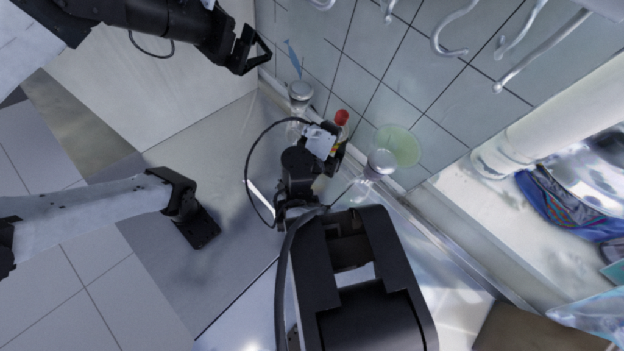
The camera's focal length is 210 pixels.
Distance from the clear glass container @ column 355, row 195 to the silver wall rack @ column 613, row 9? around 0.459 meters
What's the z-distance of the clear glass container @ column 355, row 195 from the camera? around 0.553 meters
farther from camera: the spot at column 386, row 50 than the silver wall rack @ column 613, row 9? yes
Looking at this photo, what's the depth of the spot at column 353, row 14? around 0.360 meters
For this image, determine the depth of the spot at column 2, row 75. around 0.160 meters
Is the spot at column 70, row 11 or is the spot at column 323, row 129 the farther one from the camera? the spot at column 323, row 129
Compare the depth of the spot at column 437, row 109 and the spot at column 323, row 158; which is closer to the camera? the spot at column 437, row 109
